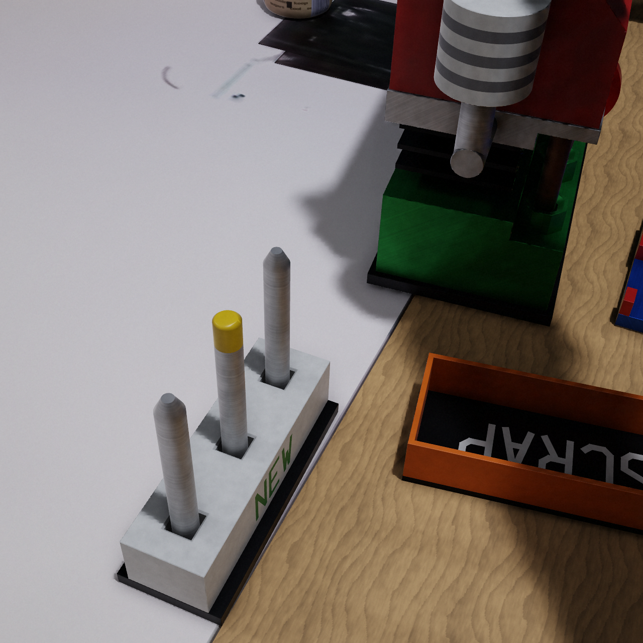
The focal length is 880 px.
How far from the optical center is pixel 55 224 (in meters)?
0.576

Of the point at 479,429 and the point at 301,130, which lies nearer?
the point at 479,429

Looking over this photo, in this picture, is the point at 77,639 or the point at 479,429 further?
the point at 479,429

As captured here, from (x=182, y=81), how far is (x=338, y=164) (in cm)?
16.7

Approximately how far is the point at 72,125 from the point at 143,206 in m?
0.118

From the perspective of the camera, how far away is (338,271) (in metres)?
0.551

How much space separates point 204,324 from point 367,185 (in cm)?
17.3

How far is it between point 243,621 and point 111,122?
0.416 m

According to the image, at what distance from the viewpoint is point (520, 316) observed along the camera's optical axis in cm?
52.0

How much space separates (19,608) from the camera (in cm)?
38.5

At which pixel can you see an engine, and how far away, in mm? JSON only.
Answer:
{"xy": [454, 180], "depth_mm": 505}

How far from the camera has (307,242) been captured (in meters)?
0.570

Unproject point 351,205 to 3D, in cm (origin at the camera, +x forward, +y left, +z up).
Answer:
(60.0, -2.0, 7.9)

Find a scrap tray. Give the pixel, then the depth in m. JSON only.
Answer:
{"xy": [535, 462], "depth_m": 0.444}

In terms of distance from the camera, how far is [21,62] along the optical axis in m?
0.726

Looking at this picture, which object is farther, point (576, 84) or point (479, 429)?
point (479, 429)

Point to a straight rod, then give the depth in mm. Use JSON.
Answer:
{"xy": [548, 181], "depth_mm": 480}

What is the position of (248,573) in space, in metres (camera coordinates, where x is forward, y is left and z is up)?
(0.396, 0.033, -0.113)

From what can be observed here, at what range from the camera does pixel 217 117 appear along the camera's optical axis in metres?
0.674

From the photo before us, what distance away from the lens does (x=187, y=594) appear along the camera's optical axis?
0.374 metres
